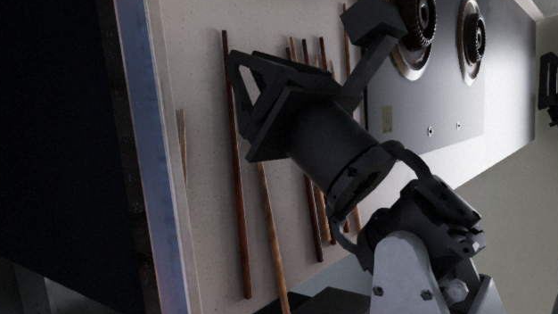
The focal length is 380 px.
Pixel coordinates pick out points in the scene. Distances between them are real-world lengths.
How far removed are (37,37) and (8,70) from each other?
0.338ft

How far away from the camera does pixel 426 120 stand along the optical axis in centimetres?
77.2

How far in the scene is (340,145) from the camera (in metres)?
0.270

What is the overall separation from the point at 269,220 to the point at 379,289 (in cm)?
18.8

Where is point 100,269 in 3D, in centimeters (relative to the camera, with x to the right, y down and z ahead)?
(-17.7, 11.3, 37.9)

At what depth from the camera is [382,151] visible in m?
0.256

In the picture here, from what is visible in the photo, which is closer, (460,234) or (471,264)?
(460,234)

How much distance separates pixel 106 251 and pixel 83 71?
0.164m

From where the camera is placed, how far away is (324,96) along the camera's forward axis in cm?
29.3

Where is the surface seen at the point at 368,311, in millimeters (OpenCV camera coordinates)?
(62, 107, 255)

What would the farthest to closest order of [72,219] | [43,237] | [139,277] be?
[43,237] > [72,219] > [139,277]

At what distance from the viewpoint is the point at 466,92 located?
98.7cm

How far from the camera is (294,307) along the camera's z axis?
2.248ft

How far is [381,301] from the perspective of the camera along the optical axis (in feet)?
0.765

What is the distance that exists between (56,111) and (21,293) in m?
0.746

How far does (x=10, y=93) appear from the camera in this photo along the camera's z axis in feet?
1.537

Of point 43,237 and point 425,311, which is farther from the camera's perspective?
point 43,237
